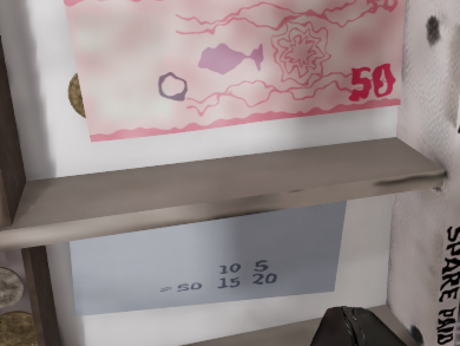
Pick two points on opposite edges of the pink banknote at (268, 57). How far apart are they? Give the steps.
Actual size ≈ 15.9 cm
Endpoints: (76, 67), (401, 51)
Apparent size = √((401 - 76)² + (67 - 51)²) = 325 px
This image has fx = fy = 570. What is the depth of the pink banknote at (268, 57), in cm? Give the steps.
Distance from the camera = focal length · actual size / apparent size = 570 · 15.9 / 325 = 27.9 cm
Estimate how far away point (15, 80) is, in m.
0.25
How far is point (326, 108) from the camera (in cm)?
29.6
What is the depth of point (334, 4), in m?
0.28
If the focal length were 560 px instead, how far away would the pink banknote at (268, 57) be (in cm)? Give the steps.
Distance from the camera = focal length · actual size / apparent size = 560 · 15.9 / 325 = 27.4 cm
